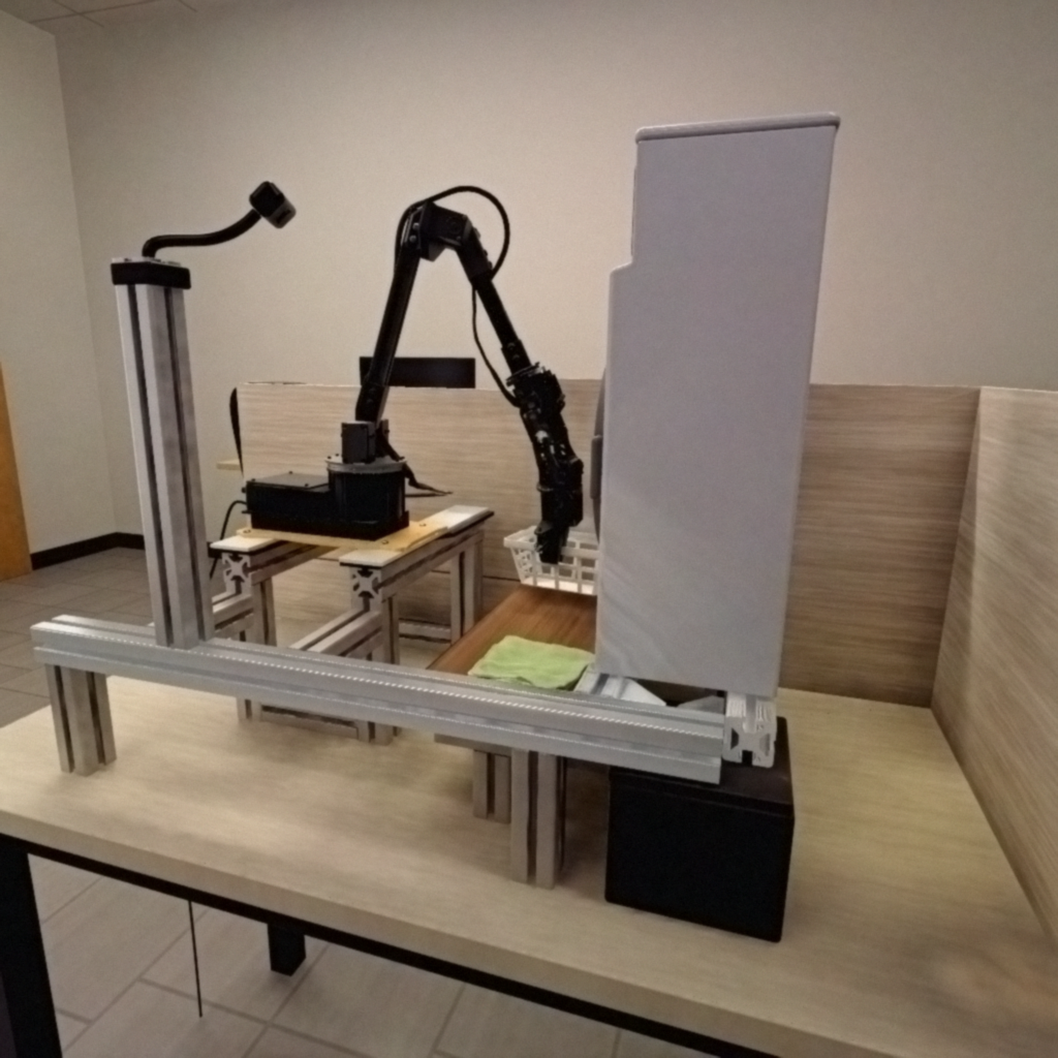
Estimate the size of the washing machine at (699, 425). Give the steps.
Actual size ≈ 44.3 cm
Edges: (671, 682), (733, 120)
Size in the image = √((733 - 671)² + (682 - 120)²) = 565 px
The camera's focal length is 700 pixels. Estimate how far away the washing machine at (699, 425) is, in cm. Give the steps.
Depth = focal length · actual size / size in the image = 700 · 44.3 / 565 = 54.9 cm
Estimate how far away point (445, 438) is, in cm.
107.2
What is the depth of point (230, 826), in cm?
68.2
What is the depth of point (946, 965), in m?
0.53
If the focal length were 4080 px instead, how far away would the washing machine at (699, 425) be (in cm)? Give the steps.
Depth = focal length · actual size / size in the image = 4080 · 44.3 / 565 = 319.9 cm
